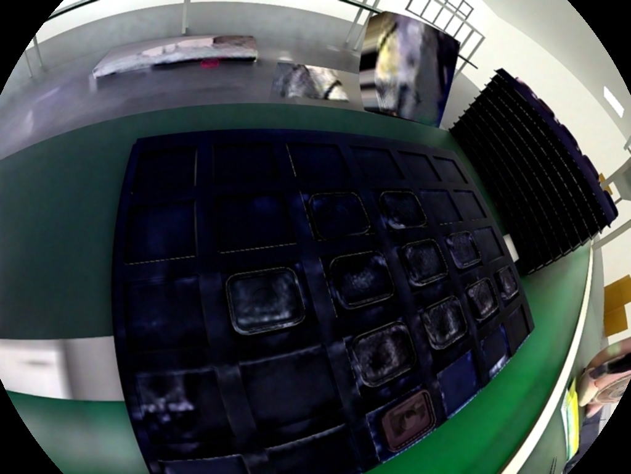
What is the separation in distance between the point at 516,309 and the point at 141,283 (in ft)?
1.34

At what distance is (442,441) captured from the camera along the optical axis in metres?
0.15

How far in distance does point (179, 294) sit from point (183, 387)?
0.202 feet

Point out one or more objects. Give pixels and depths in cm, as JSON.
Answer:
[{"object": "dark rounded block", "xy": [440, 316], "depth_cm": 18.4}]

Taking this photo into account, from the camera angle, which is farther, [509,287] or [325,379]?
[509,287]

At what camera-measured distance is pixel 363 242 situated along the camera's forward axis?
197mm

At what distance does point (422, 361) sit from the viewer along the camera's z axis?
0.16m

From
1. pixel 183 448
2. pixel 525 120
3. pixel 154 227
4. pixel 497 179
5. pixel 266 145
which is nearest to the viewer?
pixel 183 448

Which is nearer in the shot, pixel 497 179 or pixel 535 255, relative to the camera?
pixel 535 255

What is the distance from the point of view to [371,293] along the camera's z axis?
17.6 centimetres

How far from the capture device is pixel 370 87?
15.26 inches

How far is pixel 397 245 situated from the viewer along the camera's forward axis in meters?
0.21

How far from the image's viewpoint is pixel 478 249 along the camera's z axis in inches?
9.73

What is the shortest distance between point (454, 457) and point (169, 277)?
31.6cm

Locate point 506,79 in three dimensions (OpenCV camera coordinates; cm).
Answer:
(35.0, -28.9, 26.8)

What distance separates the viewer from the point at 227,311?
0.463 ft

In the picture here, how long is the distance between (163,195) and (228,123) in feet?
0.41

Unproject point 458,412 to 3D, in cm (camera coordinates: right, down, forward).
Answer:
(14.8, 18.1, 16.7)
